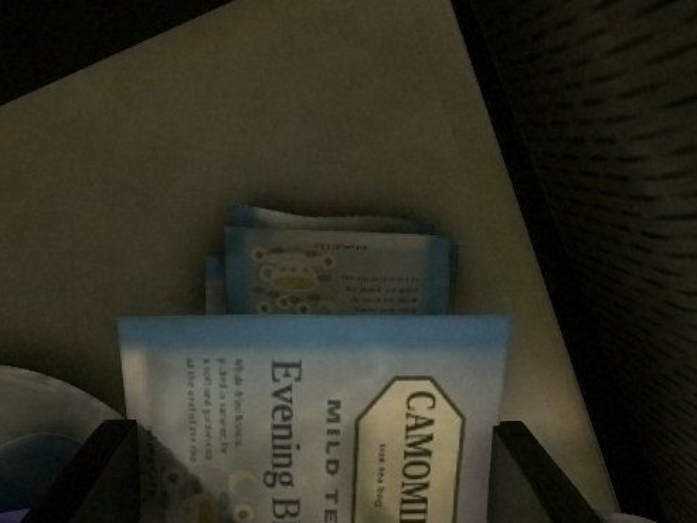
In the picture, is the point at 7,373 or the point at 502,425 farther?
the point at 7,373

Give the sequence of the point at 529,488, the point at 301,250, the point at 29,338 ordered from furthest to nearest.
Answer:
the point at 29,338, the point at 301,250, the point at 529,488

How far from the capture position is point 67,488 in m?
0.080

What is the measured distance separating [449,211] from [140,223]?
106mm

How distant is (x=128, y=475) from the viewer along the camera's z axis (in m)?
0.098

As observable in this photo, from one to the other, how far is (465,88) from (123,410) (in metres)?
0.164

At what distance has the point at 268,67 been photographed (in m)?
0.164

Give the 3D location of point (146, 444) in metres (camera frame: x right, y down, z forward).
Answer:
(-0.042, 0.038, 0.103)

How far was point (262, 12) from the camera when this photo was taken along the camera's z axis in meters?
0.161

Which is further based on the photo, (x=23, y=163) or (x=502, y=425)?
(x=23, y=163)

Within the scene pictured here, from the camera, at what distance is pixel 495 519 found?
4.11 inches

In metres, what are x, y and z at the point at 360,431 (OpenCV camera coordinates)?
(0.002, 0.034, 0.103)

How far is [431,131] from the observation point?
171 mm

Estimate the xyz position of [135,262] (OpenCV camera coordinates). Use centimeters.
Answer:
(-7.4, 0.0, 17.3)

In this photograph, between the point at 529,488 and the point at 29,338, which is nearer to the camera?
the point at 529,488

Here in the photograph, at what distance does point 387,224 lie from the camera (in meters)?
0.165

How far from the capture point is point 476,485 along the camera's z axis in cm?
10.8

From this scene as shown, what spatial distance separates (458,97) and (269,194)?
0.070 metres

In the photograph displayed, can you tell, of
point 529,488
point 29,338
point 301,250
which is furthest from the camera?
point 29,338

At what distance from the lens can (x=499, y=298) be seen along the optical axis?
0.599ft

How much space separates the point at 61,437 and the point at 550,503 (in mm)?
156

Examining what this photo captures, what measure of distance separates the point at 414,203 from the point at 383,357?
84 millimetres

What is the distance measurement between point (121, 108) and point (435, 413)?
0.137 meters
